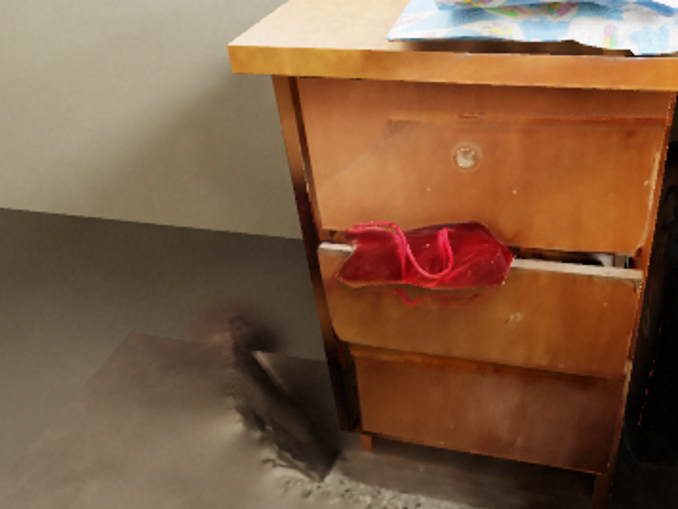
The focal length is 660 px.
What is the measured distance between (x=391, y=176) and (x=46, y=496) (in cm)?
85.1

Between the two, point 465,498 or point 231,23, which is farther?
point 231,23

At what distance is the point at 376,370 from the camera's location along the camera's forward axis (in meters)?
0.900

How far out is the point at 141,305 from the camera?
156.2cm

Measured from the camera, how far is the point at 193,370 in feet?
4.477

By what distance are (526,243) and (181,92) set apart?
1.084 metres

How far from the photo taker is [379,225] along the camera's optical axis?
2.430ft

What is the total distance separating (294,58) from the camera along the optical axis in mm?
634

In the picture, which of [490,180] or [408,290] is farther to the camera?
[408,290]

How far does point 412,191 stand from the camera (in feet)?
2.382

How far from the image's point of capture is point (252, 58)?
650 mm

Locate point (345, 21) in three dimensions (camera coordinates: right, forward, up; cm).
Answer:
(0.8, 67.6, 23.3)

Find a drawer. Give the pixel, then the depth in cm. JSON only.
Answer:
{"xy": [583, 298], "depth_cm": 69.7}

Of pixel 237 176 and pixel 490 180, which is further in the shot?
pixel 237 176

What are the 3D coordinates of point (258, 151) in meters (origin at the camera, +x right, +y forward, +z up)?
(-0.185, 1.595, 0.240)

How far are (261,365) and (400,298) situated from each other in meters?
0.632

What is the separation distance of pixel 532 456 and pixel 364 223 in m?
0.421

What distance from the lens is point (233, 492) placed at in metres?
1.112
